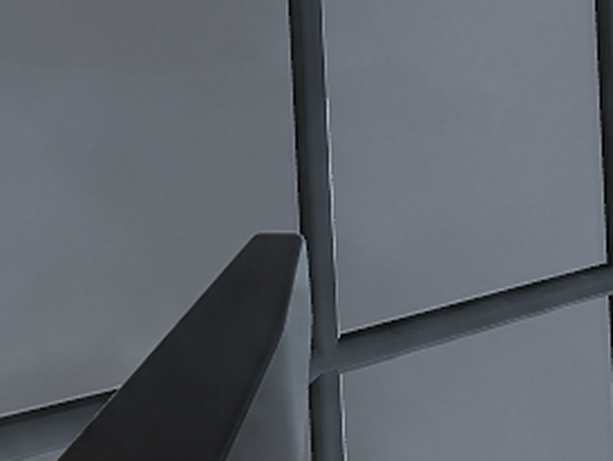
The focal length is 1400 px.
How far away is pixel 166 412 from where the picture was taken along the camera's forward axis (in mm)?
94

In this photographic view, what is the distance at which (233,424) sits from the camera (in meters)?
0.093

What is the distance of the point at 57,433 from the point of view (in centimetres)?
17.7

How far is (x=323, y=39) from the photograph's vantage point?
0.200 m

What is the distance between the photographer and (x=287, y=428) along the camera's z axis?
0.350 ft

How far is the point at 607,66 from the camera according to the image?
0.240 meters

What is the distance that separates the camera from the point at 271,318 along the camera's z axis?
10.3 cm

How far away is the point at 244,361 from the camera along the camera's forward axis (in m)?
0.098

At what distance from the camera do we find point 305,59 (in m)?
0.197

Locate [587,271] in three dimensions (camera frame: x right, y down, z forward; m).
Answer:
(0.048, 0.007, 0.241)
